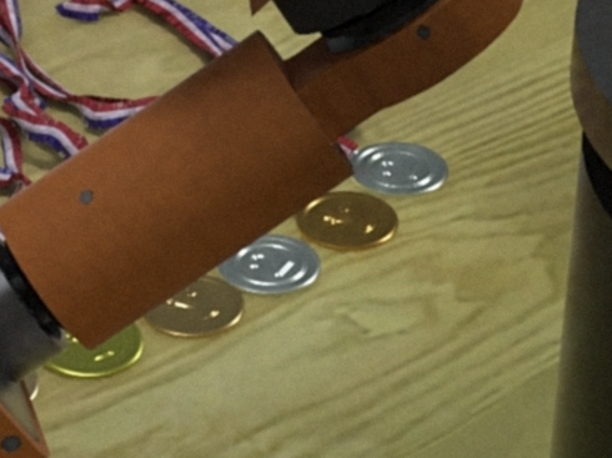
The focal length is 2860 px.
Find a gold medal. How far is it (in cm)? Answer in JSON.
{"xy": [331, 226], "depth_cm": 104.6}
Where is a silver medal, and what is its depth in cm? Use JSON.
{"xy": [394, 176], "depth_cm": 107.4}
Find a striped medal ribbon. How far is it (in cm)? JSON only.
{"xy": [101, 111], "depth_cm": 109.7}
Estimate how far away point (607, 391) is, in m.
0.618
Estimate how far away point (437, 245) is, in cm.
104.0
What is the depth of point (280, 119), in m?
0.694
